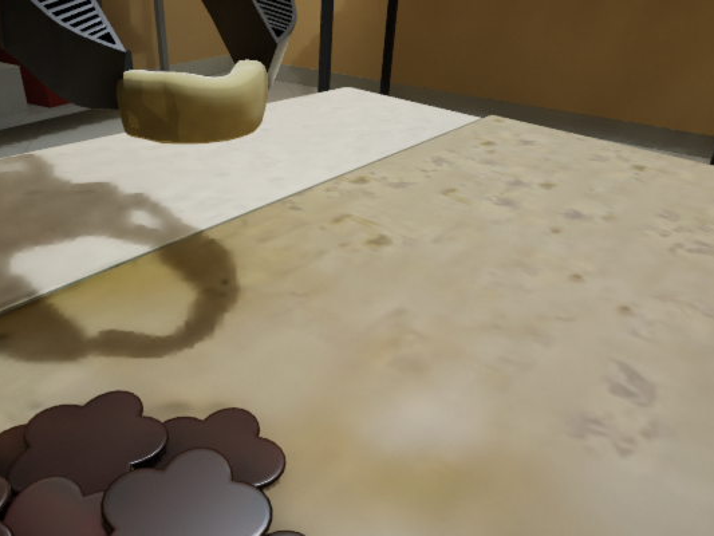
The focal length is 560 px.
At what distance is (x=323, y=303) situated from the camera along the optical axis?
235 mm

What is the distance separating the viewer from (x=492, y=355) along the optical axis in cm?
21.3

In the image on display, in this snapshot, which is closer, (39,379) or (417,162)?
(39,379)

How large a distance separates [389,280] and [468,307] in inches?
1.48

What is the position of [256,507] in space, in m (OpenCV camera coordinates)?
(-0.025, 0.059, 0.138)

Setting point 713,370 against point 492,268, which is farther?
point 492,268

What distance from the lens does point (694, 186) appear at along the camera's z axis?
39.7 cm

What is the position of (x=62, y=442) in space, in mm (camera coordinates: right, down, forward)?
(-82, 49, 153)

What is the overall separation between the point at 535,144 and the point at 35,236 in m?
0.371

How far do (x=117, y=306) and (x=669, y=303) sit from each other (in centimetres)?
23.9

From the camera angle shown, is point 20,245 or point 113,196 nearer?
point 20,245

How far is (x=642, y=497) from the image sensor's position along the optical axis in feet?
0.528

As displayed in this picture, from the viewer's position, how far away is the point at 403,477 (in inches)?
6.30

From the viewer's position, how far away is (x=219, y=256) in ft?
0.863

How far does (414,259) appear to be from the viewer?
0.275m

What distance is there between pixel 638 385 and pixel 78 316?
21.1 cm

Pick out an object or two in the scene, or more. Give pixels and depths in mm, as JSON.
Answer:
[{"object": "curved yellow block", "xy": [220, 105], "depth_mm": 170}, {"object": "dark brown disc", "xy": [4, 456], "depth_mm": 150}]

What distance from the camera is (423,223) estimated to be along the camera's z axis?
31.3 cm
